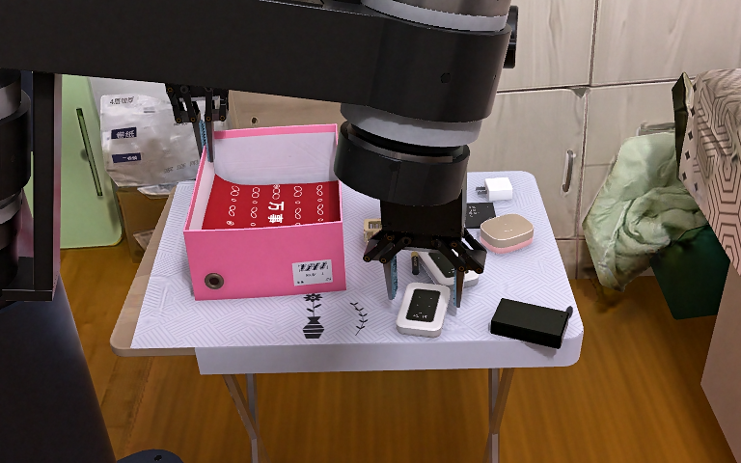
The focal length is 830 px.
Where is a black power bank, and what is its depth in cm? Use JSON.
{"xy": [542, 323], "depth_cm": 98.8}
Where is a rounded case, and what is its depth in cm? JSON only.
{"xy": [499, 229], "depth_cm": 115.0}
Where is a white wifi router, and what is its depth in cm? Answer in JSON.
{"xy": [429, 322], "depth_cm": 100.5}
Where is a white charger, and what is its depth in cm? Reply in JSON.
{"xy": [492, 187], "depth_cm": 125.9}
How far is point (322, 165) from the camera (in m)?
1.301
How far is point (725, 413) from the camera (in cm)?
174.3
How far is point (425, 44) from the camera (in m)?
0.397
